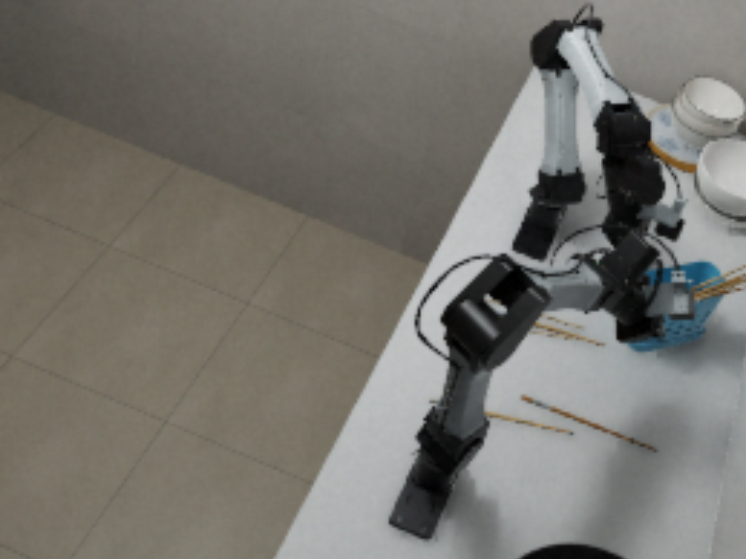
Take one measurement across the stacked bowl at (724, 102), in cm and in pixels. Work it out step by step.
True size ≈ 14.4 cm
Opposite edges: (682, 91), (745, 112)
Apparent size = √((745 − 682)² + (112 − 91)²) = 66 px
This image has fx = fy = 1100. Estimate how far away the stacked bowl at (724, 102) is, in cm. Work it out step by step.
Depth = focal length × true size ÷ apparent size = 1100 × 14.4 ÷ 66 = 240.0 cm
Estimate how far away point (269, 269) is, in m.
2.949
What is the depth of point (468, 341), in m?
1.407
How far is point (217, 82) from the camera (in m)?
2.913
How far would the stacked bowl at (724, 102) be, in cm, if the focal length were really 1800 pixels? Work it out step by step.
Depth = focal length × true size ÷ apparent size = 1800 × 14.4 ÷ 66 = 392.7 cm
